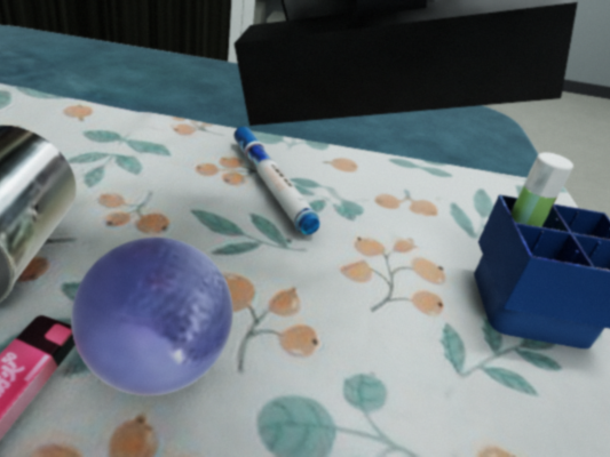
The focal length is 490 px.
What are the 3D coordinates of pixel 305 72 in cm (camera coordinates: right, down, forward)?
(0.0, -4.5, 14.1)

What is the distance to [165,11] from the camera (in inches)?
41.35

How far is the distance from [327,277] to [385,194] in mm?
119

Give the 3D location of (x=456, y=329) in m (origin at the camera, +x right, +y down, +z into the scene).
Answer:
(0.083, 0.056, 0.271)

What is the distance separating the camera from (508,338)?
0.892ft

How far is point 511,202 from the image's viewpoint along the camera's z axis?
0.292 meters

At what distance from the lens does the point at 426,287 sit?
0.297 metres

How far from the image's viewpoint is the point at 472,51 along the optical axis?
0.440ft

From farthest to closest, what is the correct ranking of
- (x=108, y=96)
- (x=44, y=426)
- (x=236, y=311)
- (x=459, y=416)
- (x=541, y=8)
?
(x=108, y=96), (x=236, y=311), (x=459, y=416), (x=44, y=426), (x=541, y=8)

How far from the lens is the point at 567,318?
0.852 feet

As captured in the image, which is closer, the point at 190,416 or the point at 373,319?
the point at 190,416

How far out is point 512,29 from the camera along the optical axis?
0.427 feet

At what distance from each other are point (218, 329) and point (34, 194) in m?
0.122

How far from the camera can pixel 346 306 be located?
0.893ft

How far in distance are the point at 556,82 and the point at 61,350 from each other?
0.212 metres

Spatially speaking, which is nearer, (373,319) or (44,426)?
(44,426)

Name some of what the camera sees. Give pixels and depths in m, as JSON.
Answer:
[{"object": "purple ball", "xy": [128, 323], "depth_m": 0.171}]
